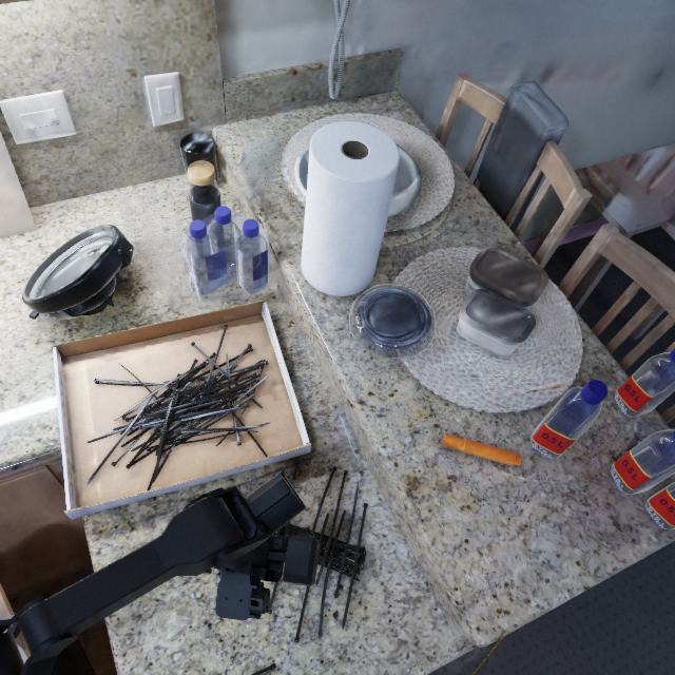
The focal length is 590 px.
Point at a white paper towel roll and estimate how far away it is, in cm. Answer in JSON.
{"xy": [352, 174], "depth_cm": 90.3}
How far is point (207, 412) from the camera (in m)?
1.088
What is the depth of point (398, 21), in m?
1.382
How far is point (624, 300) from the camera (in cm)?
121.1
